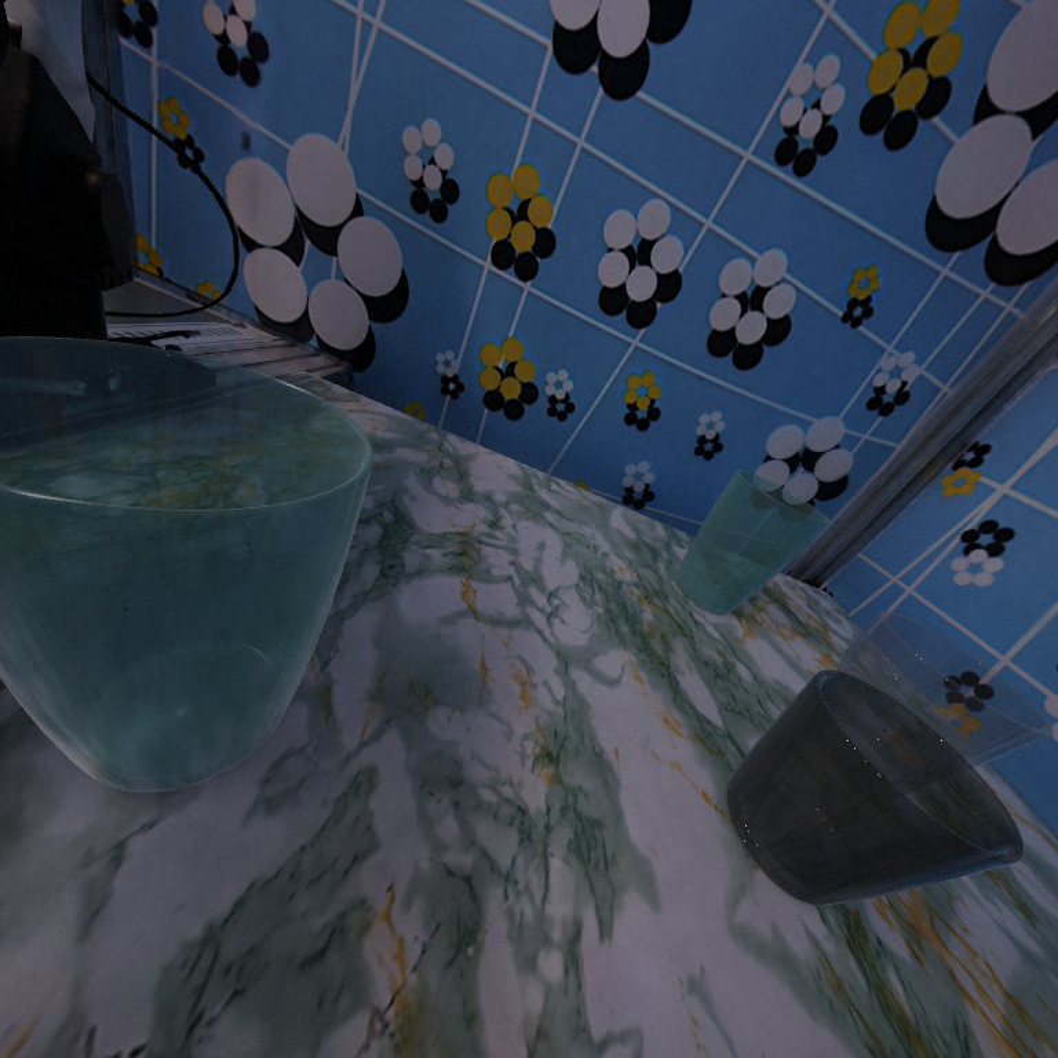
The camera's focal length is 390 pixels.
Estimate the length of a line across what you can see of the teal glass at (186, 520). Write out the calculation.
Physical span ≈ 12.6 cm
Opposite edges: (186, 352), (186, 786)
Span in pixels = 786 - 352 = 434 px
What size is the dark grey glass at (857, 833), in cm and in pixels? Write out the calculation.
Physical span ≈ 9.5 cm
Opposite edges: (799, 900), (943, 738)
Span in pixels = √((943 - 799)² + (900 - 738)²) = 217 px
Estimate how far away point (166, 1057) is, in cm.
8.7
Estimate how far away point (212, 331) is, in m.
0.43
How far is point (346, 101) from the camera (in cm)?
40.5
